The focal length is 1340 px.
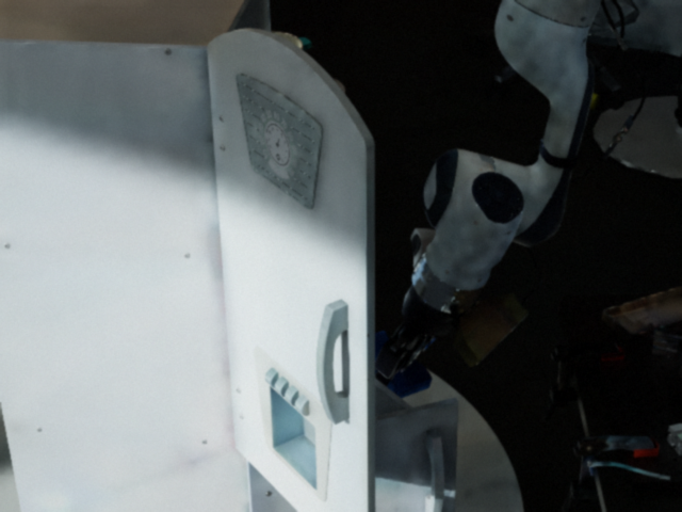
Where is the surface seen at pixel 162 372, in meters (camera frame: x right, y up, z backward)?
(-0.192, -0.126, -1.443)

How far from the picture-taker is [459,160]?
1.68m

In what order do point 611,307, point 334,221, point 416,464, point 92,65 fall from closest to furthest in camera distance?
point 334,221 → point 92,65 → point 416,464 → point 611,307

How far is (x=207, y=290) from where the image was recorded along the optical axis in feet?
4.52

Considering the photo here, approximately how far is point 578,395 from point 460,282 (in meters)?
0.36

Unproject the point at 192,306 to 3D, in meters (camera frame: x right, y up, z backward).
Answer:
(-0.155, -0.053, -1.392)

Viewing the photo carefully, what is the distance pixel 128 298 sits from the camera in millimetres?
1398

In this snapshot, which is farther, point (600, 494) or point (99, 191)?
point (600, 494)

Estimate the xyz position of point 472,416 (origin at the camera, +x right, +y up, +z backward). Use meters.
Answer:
(0.205, -0.250, -2.088)

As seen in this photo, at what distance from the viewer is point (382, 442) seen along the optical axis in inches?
60.23

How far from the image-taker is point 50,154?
1320 mm

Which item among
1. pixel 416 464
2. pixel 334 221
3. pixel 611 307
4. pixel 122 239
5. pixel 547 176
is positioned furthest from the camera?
pixel 611 307

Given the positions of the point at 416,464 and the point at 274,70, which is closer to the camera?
the point at 274,70

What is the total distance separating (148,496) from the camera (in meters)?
1.54

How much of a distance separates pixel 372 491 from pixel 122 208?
37.7 centimetres

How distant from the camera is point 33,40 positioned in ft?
4.16

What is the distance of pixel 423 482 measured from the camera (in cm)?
158.3

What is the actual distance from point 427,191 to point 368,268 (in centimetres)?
60.7

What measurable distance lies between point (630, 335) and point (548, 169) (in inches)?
15.87

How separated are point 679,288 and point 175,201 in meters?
1.03

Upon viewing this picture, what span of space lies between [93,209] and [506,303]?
0.62 metres

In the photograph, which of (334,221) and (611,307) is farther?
(611,307)

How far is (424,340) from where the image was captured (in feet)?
5.94
